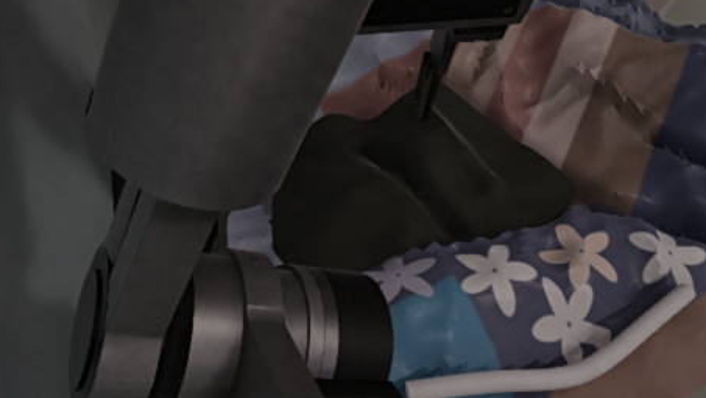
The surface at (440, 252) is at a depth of 0.39 m.
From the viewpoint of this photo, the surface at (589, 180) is 0.46 m away.
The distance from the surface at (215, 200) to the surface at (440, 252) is 0.24 m.
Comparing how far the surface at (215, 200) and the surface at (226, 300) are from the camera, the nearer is the surface at (215, 200).
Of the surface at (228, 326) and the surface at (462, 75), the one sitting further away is the surface at (462, 75).
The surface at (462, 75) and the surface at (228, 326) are 0.35 m apart.
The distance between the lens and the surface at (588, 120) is 0.48 m.
